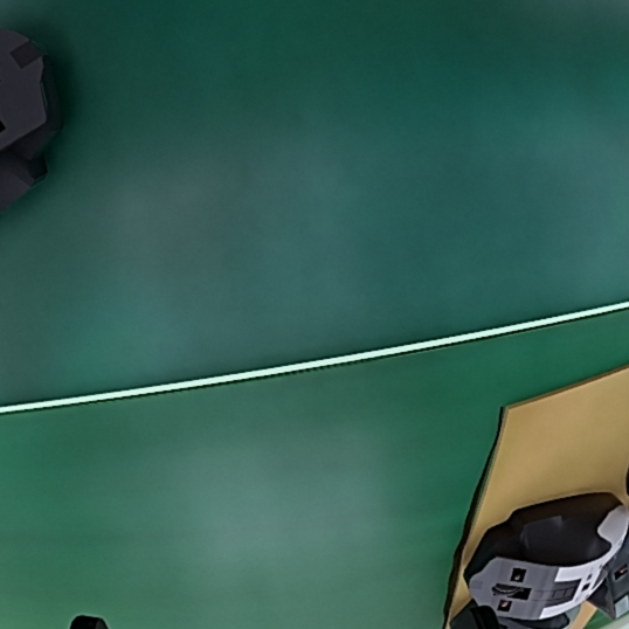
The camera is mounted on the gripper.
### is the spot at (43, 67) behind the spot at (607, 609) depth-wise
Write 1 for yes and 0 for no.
0

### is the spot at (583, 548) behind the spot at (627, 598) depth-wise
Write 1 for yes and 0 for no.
0

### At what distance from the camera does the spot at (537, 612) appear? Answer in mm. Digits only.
195

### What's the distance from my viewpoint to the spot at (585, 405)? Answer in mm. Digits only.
193

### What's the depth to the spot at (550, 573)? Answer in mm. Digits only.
184

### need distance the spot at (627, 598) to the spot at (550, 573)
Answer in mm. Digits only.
121

